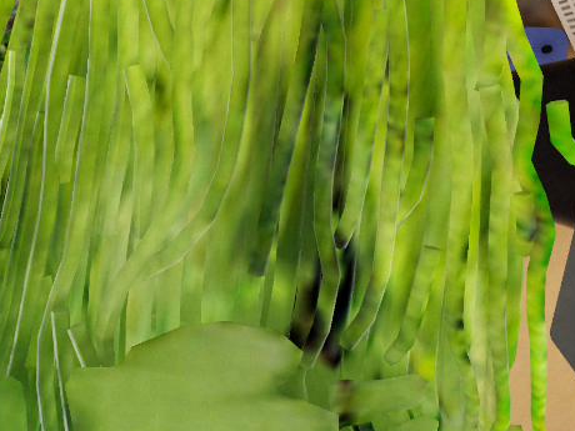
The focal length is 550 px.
(1) What's the depth to pixel x=3, y=316 in millimeters? Just the number.
Solution: 80
(2) camera to pixel x=151, y=39 distance pls
(in millimeters) Just the number.
Solution: 75
(3) Using depth, how far is pixel x=256, y=384 from pixel x=124, y=19 in millimeters? Just the number.
Solution: 49
(4) What distance is pixel x=124, y=19 from the camera at in millimeters? Just the number.
Solution: 69
(5) dist pixel x=3, y=316 to pixel x=151, y=39 in millimeters? Just the number.
Solution: 46
